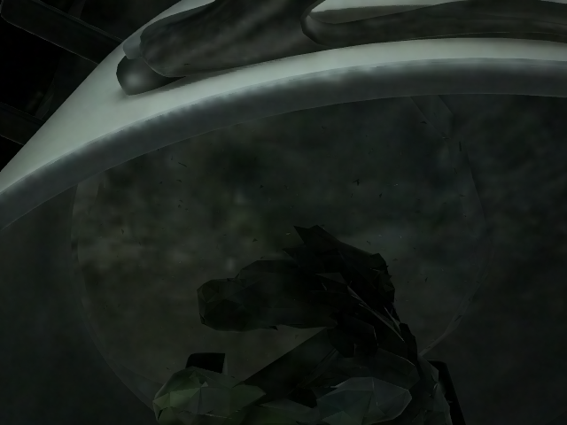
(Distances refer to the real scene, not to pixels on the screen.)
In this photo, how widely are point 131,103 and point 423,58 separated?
36mm

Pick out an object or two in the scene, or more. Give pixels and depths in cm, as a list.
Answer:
- green vegetable (386, 384): 9.6 cm

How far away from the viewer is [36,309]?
18.6 cm

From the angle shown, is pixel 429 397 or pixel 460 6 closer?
pixel 460 6

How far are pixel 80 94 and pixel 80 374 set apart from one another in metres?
0.124

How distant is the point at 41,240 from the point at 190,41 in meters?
0.123

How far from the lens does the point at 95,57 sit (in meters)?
0.181

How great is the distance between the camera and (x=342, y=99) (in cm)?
6.9

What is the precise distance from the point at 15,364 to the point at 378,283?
11.1cm

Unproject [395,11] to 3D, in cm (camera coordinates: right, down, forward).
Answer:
(1.5, -2.7, 8.6)

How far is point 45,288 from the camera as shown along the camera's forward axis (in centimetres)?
19.0

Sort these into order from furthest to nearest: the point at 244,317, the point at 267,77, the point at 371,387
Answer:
the point at 244,317, the point at 371,387, the point at 267,77

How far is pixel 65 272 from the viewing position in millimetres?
196

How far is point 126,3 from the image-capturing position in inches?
9.33

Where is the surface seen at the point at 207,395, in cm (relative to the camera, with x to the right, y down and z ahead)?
(-1.1, 2.7, 9.4)

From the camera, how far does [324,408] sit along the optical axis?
0.297 ft

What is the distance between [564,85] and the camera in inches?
2.64

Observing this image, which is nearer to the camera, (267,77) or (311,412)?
(267,77)
